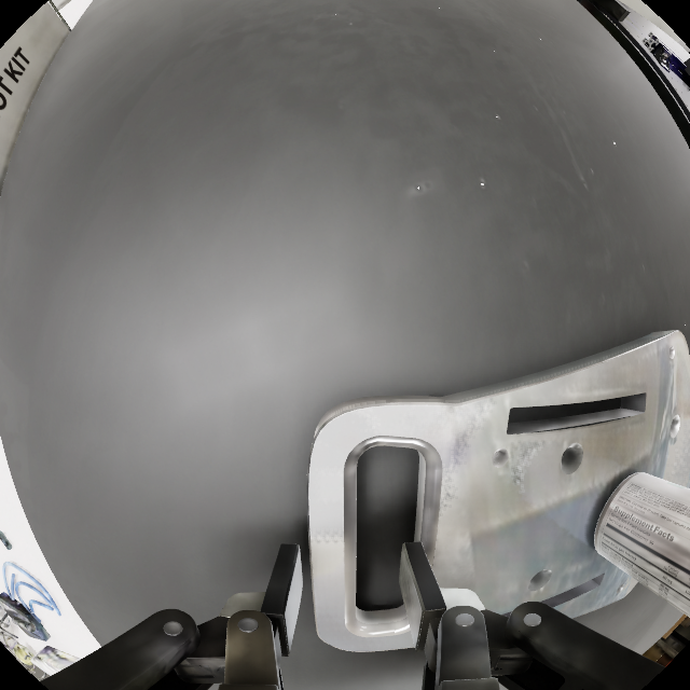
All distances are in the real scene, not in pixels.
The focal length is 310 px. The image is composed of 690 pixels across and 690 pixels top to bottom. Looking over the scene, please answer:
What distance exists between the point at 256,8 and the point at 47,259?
232 millimetres

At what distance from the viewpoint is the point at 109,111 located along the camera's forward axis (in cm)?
12.5

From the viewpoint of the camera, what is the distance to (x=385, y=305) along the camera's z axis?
0.125m

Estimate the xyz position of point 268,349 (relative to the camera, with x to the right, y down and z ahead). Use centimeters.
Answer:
(-3.0, 0.2, 12.3)

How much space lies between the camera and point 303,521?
121 mm

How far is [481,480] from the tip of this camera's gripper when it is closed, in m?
0.059

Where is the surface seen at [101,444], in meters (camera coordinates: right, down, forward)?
(-0.122, 0.050, 0.119)

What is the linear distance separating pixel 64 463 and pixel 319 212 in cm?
19.2

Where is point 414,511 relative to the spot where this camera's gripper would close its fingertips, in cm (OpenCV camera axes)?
(2.8, -0.9, 2.5)

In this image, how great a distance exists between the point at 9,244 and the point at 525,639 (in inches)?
12.62

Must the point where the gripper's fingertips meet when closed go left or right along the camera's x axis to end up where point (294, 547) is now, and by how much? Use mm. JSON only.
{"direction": "left", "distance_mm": 20}

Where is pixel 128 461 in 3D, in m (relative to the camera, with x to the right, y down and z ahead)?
(-0.104, 0.056, 0.119)

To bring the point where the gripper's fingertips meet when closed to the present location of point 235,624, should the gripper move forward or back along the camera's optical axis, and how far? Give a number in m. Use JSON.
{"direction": "back", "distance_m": 0.046}

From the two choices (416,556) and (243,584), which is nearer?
(416,556)

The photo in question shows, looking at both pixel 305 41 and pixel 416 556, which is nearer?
pixel 416 556

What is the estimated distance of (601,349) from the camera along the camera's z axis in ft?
0.421

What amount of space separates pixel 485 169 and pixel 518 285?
6.1 centimetres

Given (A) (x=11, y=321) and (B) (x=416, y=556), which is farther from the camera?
(A) (x=11, y=321)

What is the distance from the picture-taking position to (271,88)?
0.128 meters

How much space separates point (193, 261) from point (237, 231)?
0.078 ft

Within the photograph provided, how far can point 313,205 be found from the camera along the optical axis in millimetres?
126

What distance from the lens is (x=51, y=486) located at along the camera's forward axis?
4.55 inches

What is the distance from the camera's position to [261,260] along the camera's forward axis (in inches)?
4.89

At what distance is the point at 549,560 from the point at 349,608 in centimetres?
9.8

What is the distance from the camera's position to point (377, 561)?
121 mm
